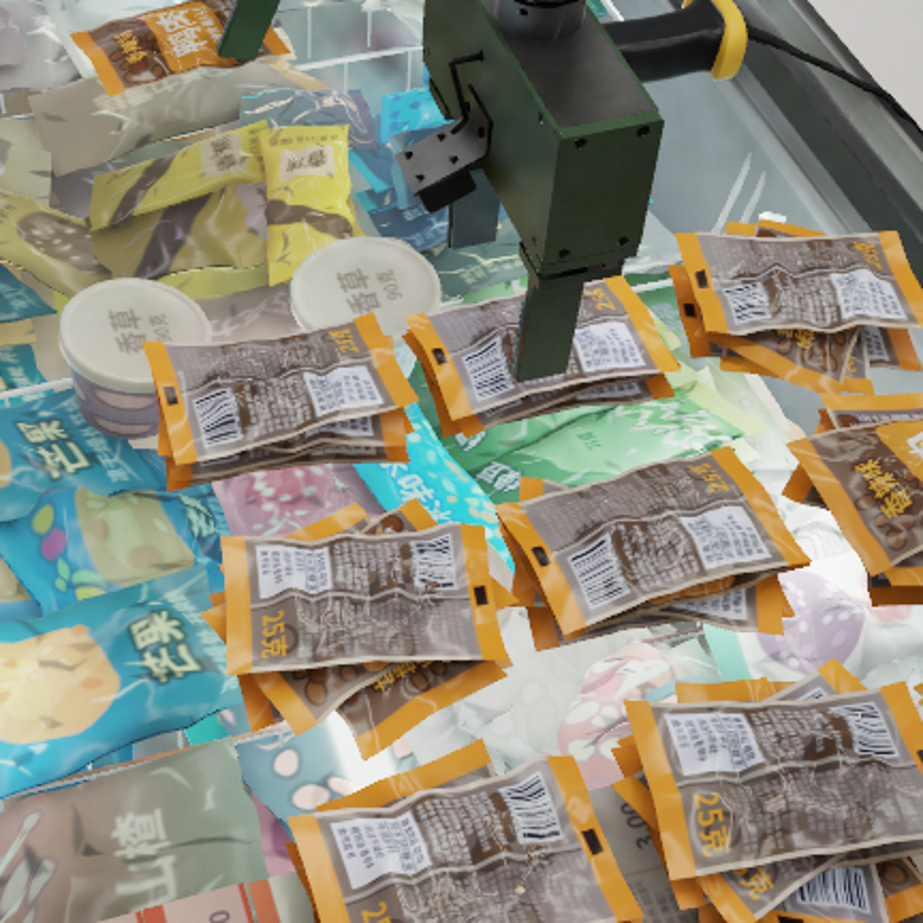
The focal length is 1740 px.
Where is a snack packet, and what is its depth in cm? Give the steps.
Position in the image: (793, 274)
Edges: (692, 284), (918, 282)
Apparent size = √((918 − 692)² + (284 − 282)²) = 226 px
Physical size ≈ 11.4 cm
Depth = focal length × physical size ÷ apparent size = 1740 × 11.4 ÷ 226 = 87.8 cm
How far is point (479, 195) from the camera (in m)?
0.832
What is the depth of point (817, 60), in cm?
103.0
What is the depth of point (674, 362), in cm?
84.1
